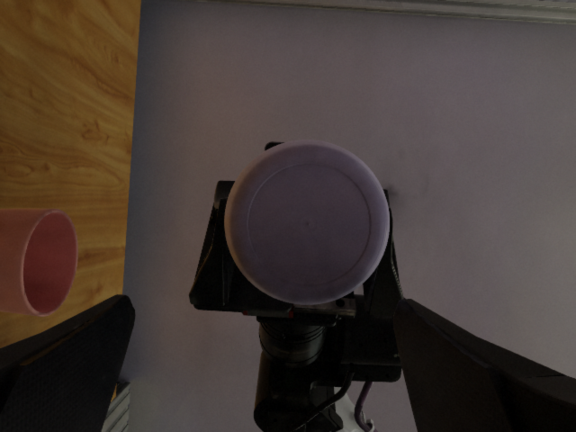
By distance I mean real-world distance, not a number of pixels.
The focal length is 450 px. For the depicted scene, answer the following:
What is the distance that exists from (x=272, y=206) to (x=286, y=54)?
74.3 centimetres

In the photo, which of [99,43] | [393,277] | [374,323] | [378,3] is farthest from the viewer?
[378,3]

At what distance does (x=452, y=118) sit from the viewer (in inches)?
32.64

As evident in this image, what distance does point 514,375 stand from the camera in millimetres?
83

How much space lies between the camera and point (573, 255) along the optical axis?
0.83 metres

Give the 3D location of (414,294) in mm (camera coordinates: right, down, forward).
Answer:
(236, 147, 833)

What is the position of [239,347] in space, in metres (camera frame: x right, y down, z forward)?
(-0.091, 0.248, 0.840)

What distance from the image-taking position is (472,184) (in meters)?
0.83

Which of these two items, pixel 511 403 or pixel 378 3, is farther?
pixel 378 3

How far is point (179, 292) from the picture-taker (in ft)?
2.76

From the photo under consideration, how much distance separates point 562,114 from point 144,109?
2.544 ft

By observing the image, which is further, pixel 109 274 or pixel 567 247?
pixel 567 247

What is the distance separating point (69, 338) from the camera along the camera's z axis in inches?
4.04

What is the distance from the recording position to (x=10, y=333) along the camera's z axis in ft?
1.51

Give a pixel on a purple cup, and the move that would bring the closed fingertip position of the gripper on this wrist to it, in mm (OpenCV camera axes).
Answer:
(282, 226), offset (6, -21, 9)

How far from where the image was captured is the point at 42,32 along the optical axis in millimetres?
482

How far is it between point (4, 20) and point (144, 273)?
1.683 ft

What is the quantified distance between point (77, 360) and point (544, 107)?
922 millimetres
